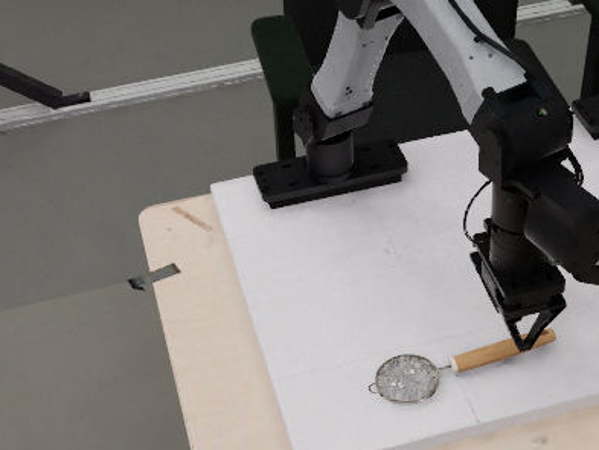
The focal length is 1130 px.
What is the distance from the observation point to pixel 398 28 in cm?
211.0

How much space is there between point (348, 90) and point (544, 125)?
35.3 cm

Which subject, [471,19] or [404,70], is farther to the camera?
[404,70]

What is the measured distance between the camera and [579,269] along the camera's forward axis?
1033 millimetres

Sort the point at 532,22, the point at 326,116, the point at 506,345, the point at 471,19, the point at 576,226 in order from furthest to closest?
1. the point at 532,22
2. the point at 326,116
3. the point at 506,345
4. the point at 471,19
5. the point at 576,226

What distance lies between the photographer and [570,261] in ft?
3.345

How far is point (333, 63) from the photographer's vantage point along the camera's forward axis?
1.312 metres

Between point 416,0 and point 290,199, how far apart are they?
1.478ft

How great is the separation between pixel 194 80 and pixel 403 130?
3.330 ft

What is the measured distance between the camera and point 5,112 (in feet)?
9.129

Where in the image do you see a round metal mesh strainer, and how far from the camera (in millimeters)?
(508, 347), 1231 millimeters

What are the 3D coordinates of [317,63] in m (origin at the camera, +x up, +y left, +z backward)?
(0.304, -0.035, -2.126)

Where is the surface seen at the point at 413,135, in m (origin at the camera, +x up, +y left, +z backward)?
(0.154, -0.196, -1.920)

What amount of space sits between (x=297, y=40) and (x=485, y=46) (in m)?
0.770

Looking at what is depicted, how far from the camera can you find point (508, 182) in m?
1.043

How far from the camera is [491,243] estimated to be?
1124 millimetres

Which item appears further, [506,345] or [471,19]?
[506,345]

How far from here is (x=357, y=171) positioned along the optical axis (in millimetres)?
1483
